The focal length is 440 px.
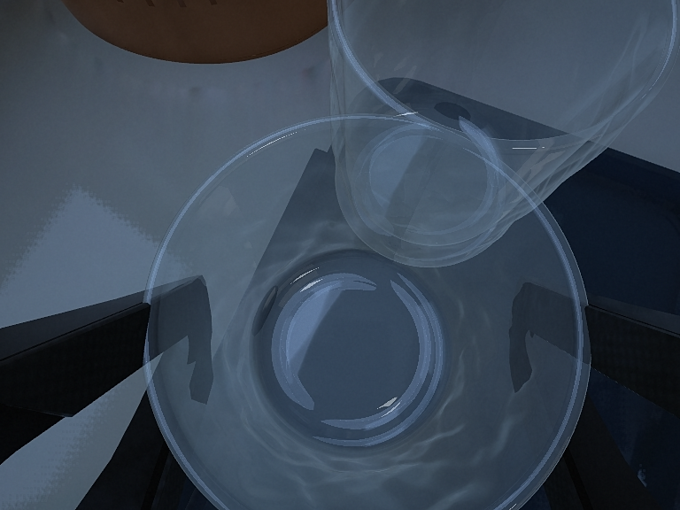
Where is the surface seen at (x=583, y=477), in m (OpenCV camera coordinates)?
(0.039, 0.035, 0.071)

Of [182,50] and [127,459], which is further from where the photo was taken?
[182,50]

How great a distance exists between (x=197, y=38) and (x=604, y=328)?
0.585 feet

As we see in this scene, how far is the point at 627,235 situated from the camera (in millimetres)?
167

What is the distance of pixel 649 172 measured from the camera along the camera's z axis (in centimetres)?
16.3

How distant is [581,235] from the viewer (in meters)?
0.168

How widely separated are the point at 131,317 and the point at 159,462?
2.9cm

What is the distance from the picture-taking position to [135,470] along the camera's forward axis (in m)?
0.072

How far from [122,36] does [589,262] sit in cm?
20.6

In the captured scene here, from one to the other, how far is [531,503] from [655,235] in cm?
10.7

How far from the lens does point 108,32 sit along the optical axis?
0.610 feet

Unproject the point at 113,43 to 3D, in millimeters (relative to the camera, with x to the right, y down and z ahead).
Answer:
(-98, -92, 193)

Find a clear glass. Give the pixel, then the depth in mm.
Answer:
(413,324), 145 mm

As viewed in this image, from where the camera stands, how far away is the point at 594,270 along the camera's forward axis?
0.538 feet

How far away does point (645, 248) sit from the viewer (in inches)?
6.54

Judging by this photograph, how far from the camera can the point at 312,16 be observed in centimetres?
18.7

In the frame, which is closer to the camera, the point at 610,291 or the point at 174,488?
the point at 174,488

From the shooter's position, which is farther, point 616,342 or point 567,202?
point 567,202
